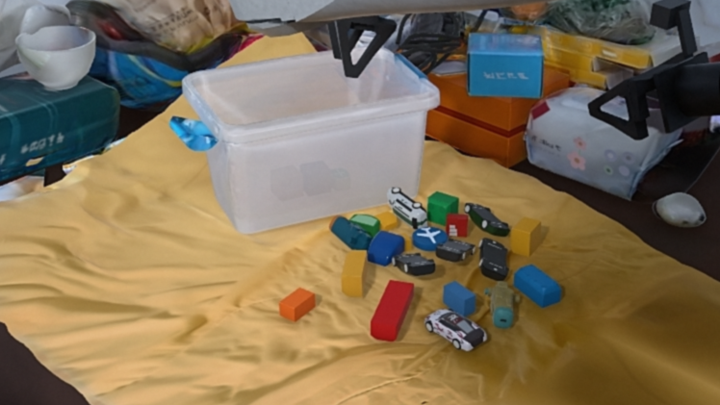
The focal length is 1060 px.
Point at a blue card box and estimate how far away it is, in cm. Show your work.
Position in the image: (494, 72)
Opposite edges: (466, 64), (543, 67)
Size in the image = sqrt((543 - 466)^2 + (67 - 64)^2) = 77 px
True size: about 9.7 cm
Distance from the camera = focal length * true size / size in the image = 1060 * 9.7 / 77 = 133.5 cm
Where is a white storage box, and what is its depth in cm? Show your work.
Position in the image: (283, 154)
Opposite edges: (206, 155), (426, 117)
Size in the image = sqrt((426 - 206)^2 + (155 - 117)^2) = 223 px
True size: about 25.7 cm
Distance from the camera = focal length * true size / size in the image = 1060 * 25.7 / 223 = 122.2 cm
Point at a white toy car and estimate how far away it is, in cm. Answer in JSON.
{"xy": [443, 320], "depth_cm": 101.4}
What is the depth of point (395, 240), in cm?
114.2
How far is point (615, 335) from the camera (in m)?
1.024
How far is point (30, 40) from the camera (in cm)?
139.4
